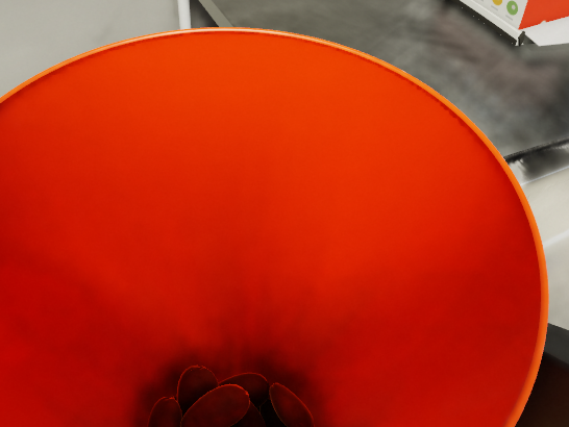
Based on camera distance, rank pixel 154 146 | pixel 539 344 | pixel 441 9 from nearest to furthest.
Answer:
pixel 539 344 → pixel 154 146 → pixel 441 9

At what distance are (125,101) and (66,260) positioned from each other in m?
0.035

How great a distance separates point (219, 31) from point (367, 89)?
2.7cm

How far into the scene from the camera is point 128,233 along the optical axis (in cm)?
10.4

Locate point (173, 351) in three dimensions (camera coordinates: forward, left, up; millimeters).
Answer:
(141, 33, -42)

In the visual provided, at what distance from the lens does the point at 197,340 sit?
144 mm

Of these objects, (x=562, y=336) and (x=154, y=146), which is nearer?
(x=562, y=336)

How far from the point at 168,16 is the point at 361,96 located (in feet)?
2.790

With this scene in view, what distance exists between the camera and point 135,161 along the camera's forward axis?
9.4 centimetres

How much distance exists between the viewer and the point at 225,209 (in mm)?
111

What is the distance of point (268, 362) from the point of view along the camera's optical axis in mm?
153

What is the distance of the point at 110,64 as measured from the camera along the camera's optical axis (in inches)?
3.06

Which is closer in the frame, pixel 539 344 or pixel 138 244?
pixel 539 344

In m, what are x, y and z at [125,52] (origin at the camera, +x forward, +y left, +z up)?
(0.078, 0.027, 0.028)

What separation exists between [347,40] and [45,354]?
529mm

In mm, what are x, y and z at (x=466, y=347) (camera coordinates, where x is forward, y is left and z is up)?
(67, -27, -20)

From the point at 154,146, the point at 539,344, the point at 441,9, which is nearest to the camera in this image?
the point at 539,344

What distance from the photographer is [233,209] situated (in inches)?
4.36

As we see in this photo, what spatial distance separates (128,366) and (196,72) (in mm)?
84

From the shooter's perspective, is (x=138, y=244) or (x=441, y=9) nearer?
(x=138, y=244)

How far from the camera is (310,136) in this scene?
93 millimetres

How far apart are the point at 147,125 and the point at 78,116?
14 millimetres

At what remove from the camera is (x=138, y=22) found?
31.83 inches
